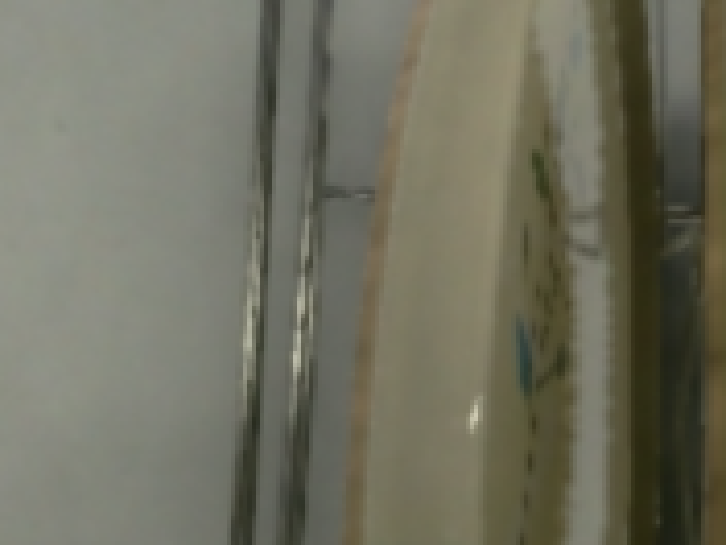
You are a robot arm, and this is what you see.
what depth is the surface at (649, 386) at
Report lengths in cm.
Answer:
29.3 cm.
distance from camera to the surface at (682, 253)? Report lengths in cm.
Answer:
31.7 cm.
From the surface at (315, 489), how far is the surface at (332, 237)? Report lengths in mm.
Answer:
65 mm.
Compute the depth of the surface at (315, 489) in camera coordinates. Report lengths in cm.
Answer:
30.3 cm.
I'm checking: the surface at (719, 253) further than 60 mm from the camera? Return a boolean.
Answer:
True
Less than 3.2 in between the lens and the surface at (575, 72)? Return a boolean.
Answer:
False
